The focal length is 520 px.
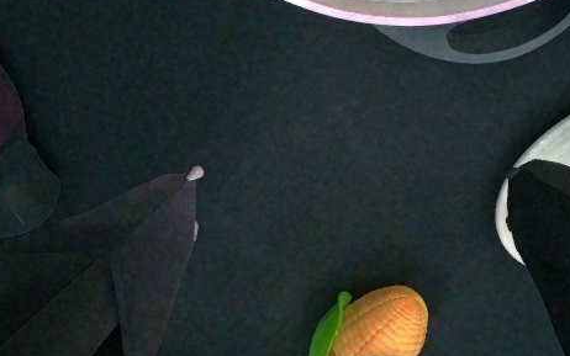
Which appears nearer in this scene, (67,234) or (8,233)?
(67,234)

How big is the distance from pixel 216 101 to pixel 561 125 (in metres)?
0.116

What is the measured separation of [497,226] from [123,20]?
15.3cm

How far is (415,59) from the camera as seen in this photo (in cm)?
16.6

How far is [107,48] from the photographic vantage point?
163 millimetres

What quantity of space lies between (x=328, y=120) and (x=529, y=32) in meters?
0.081

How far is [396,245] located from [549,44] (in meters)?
0.103

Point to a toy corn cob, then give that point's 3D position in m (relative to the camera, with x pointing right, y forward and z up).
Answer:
[354, 354], at (0.029, 0.219, -0.073)

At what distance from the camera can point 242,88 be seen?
0.567ft

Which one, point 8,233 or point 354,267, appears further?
point 354,267

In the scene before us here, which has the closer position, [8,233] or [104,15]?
[104,15]

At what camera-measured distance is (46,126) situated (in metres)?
0.182

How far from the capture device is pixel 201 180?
19.9cm

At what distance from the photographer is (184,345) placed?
270mm

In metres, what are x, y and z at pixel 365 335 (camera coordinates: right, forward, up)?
(0.033, 0.215, -0.064)

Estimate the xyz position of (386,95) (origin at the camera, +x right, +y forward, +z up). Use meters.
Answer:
(0.035, 0.175, 0.028)

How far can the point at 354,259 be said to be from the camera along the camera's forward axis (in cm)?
23.0

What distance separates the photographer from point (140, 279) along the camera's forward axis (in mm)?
69
